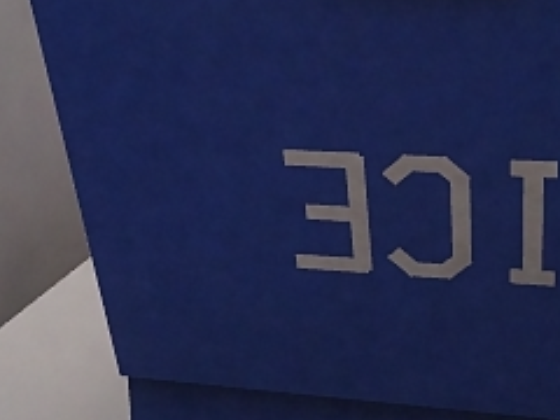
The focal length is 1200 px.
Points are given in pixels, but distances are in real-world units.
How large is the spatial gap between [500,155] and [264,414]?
10.9 cm

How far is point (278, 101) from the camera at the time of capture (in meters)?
0.26

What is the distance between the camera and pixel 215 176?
0.913 feet

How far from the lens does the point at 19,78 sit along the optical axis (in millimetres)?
542

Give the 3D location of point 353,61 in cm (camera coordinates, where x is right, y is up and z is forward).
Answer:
(1.5, 3.1, 25.1)

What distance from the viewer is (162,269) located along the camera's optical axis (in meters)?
0.30

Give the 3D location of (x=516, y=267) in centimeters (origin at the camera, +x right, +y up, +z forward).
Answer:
(5.4, -1.3, 27.4)

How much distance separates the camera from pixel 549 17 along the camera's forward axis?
0.23m

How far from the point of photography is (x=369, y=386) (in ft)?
1.01

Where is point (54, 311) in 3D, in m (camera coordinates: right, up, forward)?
(-0.091, -0.041, 0.486)

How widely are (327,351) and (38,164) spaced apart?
297mm

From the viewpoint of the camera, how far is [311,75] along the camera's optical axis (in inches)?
10.07

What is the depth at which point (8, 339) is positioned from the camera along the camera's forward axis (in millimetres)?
461

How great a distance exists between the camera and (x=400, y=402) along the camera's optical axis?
12.13 inches

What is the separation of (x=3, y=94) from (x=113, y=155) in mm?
264
